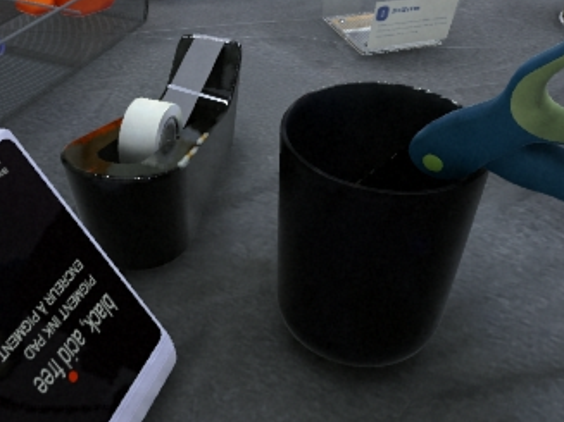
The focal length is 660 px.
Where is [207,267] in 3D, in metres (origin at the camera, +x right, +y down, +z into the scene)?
(-0.039, 0.030, 0.344)

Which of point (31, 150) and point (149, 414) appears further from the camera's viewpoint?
point (31, 150)

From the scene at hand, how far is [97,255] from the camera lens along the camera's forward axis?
25.5 centimetres

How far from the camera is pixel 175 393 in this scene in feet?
0.928

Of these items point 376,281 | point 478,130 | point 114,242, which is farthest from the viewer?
point 114,242

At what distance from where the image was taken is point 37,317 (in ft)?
0.743

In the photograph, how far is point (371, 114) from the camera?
29.9 cm

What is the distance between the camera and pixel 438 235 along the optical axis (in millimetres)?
244

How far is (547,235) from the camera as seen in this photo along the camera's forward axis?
38.2cm

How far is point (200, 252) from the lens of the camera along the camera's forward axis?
1.160ft

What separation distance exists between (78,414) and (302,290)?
0.325ft

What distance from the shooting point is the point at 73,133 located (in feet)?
1.440

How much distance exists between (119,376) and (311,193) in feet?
0.327

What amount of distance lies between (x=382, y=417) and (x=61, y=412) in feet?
0.427

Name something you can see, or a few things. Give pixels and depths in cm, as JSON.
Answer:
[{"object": "empty clear container", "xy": [378, 7], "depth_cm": 51.6}, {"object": "black tape dispenser", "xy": [112, 193], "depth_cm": 29.7}]

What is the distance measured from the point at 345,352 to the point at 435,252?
2.50 inches

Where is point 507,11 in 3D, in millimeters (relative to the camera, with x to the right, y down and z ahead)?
(220, -195, 650)

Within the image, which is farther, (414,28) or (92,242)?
(414,28)
